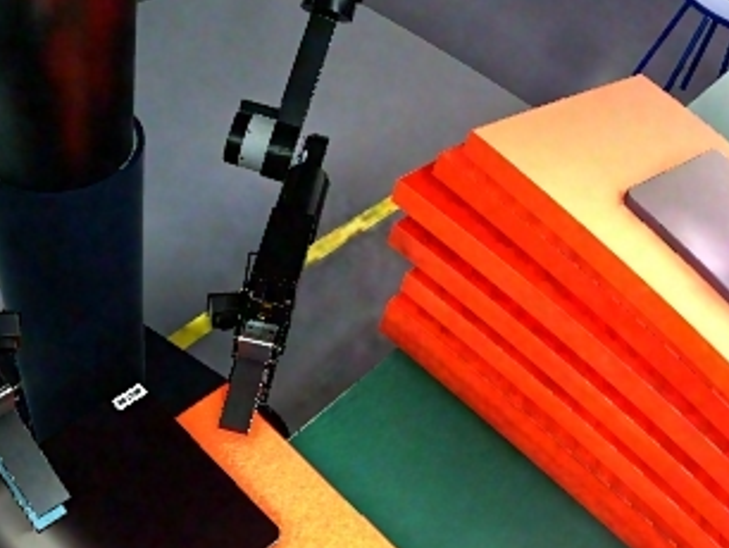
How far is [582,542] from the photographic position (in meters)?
0.582

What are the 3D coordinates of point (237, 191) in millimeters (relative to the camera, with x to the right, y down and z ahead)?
(-317, -209, 1898)

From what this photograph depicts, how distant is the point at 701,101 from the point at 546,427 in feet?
2.779

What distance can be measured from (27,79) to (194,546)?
35.9 cm

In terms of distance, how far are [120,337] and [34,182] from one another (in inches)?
9.20

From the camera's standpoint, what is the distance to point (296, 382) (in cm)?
154.1

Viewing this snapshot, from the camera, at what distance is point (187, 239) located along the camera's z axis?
175.0 cm

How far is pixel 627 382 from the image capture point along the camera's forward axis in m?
0.534

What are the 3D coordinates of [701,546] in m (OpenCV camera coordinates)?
(0.268, 0.205, 0.533)

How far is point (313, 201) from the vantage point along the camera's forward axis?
0.744m

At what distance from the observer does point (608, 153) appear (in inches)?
23.56

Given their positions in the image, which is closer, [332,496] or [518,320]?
[332,496]

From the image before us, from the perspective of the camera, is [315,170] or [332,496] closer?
[332,496]

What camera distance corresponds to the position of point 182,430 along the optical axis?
0.538 m

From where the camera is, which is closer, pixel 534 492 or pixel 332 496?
pixel 332 496

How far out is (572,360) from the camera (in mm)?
568

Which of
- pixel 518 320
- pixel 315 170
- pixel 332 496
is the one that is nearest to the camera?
pixel 332 496

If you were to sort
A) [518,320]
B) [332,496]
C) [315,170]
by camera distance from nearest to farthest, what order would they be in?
[332,496] < [518,320] < [315,170]

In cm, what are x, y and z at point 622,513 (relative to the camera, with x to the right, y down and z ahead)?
(21.3, 18.9, 57.6)

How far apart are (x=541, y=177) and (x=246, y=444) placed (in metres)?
0.295

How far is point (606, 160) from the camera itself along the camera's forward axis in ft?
1.935

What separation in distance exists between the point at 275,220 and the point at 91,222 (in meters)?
0.161

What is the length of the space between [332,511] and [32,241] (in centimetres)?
35.0
